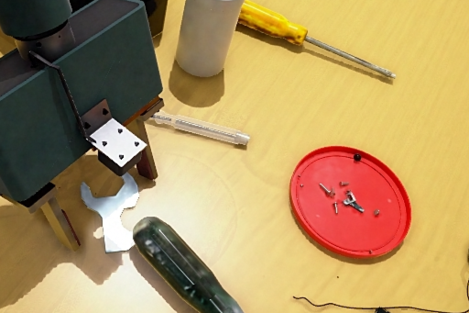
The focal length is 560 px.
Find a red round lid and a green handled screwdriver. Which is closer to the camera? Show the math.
Red round lid: pixel (360, 233), depth ≈ 52.2 cm
Green handled screwdriver: pixel (212, 306), depth ≈ 43.2 cm
Depths: 43.2 < 52.2
Closer: green handled screwdriver
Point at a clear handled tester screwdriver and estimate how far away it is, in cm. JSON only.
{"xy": [217, 128], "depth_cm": 53.9}
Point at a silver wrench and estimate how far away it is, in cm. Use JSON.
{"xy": [112, 205], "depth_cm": 48.6}
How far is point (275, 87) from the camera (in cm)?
60.1
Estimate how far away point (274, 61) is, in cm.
62.1
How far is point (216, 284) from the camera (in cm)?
44.1
